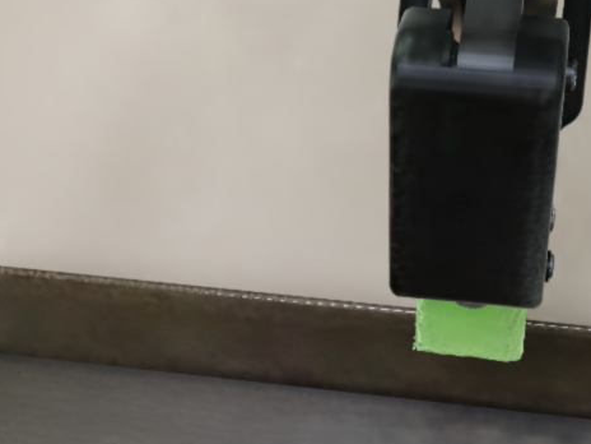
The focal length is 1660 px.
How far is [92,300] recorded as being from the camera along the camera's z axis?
47.1 cm

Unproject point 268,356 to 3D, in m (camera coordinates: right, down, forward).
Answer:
(-0.008, 0.038, 0.472)

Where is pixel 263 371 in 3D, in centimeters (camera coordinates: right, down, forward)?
(-0.9, 4.3, 47.6)

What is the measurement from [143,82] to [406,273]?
260 mm

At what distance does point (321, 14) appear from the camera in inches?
21.32

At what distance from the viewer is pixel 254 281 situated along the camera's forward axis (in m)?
0.510

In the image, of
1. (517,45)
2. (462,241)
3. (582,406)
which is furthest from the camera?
(582,406)

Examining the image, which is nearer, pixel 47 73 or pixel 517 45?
pixel 517 45

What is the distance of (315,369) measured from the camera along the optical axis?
0.472 meters

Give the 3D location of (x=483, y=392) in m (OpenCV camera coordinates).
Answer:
(0.052, 0.047, 0.466)

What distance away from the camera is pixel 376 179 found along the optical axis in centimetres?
51.8

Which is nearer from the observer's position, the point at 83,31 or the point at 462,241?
the point at 462,241

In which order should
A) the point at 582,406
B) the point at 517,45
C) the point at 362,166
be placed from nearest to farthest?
the point at 517,45 → the point at 582,406 → the point at 362,166

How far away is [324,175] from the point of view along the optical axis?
52.0cm

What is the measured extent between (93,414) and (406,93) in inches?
9.59

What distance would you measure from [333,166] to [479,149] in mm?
254

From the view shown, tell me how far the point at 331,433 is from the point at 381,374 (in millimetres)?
22

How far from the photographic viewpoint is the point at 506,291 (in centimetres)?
29.4

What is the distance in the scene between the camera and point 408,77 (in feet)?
0.852

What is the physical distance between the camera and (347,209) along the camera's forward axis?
51.5 centimetres

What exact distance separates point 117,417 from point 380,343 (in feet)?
0.262

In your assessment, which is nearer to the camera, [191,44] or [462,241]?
[462,241]
